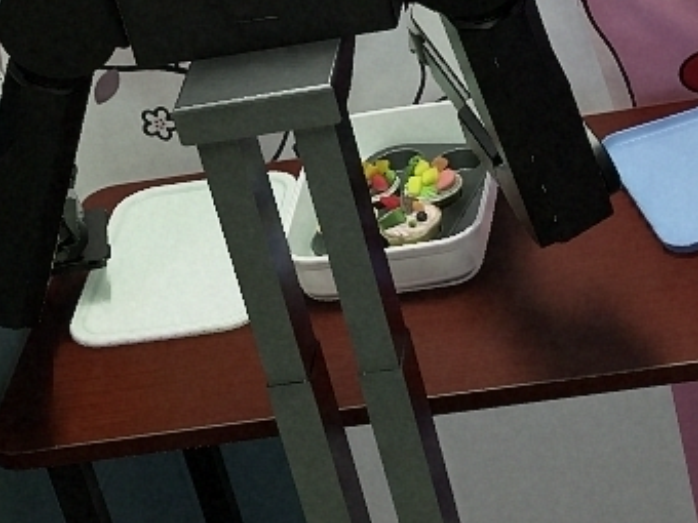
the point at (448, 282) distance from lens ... 9.8 ft
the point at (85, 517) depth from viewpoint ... 9.9 ft
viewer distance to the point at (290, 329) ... 8.3 ft
